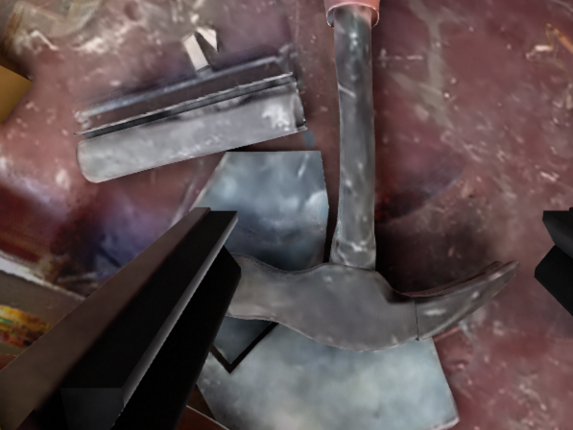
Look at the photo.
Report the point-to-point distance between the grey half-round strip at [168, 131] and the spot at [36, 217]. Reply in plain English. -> approx 0.095 meters
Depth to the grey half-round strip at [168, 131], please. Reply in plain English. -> Maybe 0.203 meters.
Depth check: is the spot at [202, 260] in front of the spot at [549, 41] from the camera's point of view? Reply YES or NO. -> YES
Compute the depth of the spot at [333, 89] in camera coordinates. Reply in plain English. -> Somewhere near 0.216 meters.
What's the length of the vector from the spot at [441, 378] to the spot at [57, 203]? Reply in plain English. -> 0.214 meters
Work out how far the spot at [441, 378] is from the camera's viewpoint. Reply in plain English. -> 0.190 meters from the camera.
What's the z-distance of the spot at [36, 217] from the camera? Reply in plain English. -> Estimated at 0.242 meters.
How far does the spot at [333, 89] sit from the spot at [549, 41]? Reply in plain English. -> Roughly 0.112 meters.
